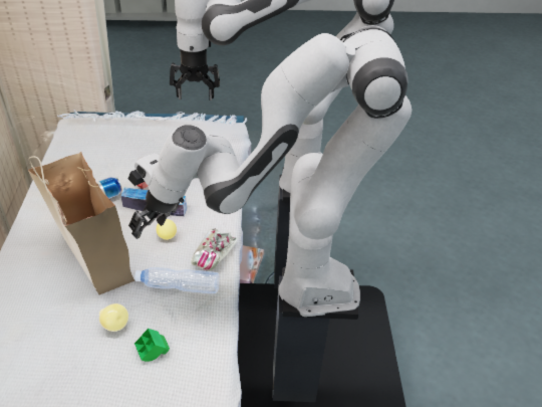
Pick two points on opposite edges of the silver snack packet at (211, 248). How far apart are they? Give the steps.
Real span ≈ 8.0 cm
Opposite edges: (201, 242), (224, 257)
Span in pixels = √((224 − 201)² + (257 − 242)²) = 27 px
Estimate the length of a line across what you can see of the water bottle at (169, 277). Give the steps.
Real span ≈ 22.1 cm
Opposite edges: (140, 275), (218, 283)
Span in pixels = √((218 − 140)² + (283 − 275)²) = 78 px
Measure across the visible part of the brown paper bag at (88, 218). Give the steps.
Real span ≈ 38.8 cm
Opposite edges: (57, 160), (123, 285)
Span in pixels = √((123 − 57)² + (285 − 160)²) = 141 px
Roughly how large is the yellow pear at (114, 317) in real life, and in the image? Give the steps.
Real span ≈ 7.3 cm
Opposite edges: (99, 317), (128, 317)
Span in pixels = 128 − 99 = 29 px
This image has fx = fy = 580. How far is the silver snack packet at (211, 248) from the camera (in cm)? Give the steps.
Distance = focal length × real span / span in pixels = 580 × 8.0 / 27 = 171.9 cm
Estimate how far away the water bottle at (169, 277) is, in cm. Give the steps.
Distance = focal length × real span / span in pixels = 580 × 22.1 / 78 = 164.3 cm
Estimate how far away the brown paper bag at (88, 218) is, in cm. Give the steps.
Distance = focal length × real span / span in pixels = 580 × 38.8 / 141 = 159.6 cm
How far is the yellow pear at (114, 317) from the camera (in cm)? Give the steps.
Distance = focal length × real span / span in pixels = 580 × 7.3 / 29 = 146.0 cm
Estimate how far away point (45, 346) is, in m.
1.494
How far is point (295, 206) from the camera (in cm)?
131.7
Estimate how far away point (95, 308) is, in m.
1.586
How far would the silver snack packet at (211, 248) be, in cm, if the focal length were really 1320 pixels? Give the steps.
Distance = focal length × real span / span in pixels = 1320 × 8.0 / 27 = 391.1 cm
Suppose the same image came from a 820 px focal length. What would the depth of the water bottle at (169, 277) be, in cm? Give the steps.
Distance = focal length × real span / span in pixels = 820 × 22.1 / 78 = 232.3 cm
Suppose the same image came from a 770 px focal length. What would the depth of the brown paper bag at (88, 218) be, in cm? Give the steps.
Distance = focal length × real span / span in pixels = 770 × 38.8 / 141 = 211.9 cm
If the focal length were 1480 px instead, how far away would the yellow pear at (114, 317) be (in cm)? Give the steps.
Distance = focal length × real span / span in pixels = 1480 × 7.3 / 29 = 372.6 cm
